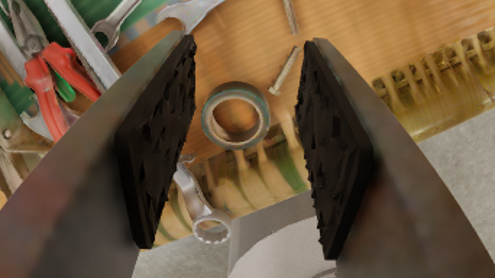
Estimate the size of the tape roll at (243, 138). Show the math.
Real size ≈ 5.3 cm
Opposite edges: (235, 81), (235, 150)
Apparent size = 150 - 81 = 69 px
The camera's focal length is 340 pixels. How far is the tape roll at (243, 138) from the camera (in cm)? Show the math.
Depth = focal length · real size / apparent size = 340 · 5.3 / 69 = 26.1 cm
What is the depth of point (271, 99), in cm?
25.3
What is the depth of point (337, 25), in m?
0.216
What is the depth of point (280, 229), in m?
0.575
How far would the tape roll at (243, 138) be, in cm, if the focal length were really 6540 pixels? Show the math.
Depth = focal length · real size / apparent size = 6540 · 5.3 / 69 = 502.3 cm
